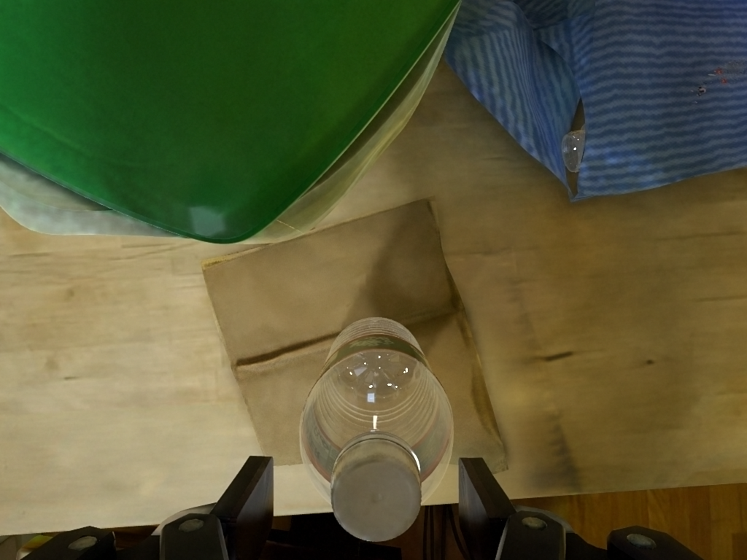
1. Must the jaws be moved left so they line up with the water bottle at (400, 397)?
Nope
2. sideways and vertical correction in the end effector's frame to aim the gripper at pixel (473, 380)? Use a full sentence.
In the gripper's own frame, pointing the fingers straight at pixel (473, 380) calls for a shift of 74 millimetres to the right and 13 millimetres down.
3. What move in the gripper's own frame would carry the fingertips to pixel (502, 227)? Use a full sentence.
The fingertips will meet pixel (502, 227) after a gripper-frame move of 95 millimetres to the right, 98 millimetres up and 189 millimetres forward.
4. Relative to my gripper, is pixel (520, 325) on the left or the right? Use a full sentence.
The lateral correction needed for pixel (520, 325) is to the right.
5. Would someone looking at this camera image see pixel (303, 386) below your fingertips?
Nope.
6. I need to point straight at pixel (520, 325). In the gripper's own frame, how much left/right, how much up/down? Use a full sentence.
The alignment correction needed for pixel (520, 325) in the gripper's frame is 109 millimetres to the right and 27 millimetres up.
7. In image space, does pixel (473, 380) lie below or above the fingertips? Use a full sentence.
Pixel (473, 380) appears above the fingertips in the shot.
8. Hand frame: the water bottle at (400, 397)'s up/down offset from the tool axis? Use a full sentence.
In the gripper's frame, the water bottle at (400, 397) sits relative to its pointing line, up or down, at 21 millimetres up.
